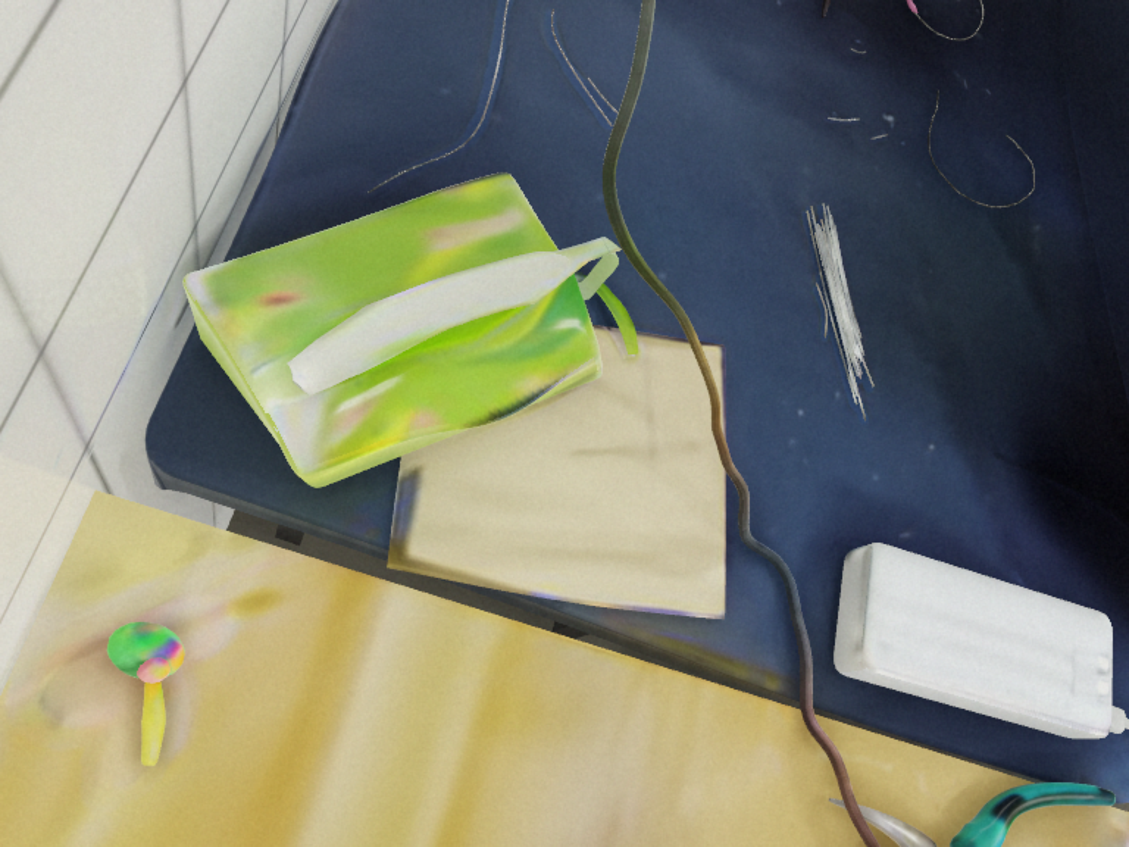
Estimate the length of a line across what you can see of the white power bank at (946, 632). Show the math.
Real span ≈ 15.3 cm
Edges: (839, 603), (1111, 678)
Span in the image = √((1111 - 839)² + (678 - 603)²) = 282 px
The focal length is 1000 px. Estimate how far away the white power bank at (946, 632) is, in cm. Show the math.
Distance = focal length × real span / span in the image = 1000 × 15.3 / 282 = 54.3 cm
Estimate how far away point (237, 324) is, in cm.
39.4
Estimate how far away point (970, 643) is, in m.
0.502
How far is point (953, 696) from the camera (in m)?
0.492
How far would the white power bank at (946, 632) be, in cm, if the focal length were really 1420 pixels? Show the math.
Distance = focal length × real span / span in the image = 1420 × 15.3 / 282 = 77.0 cm
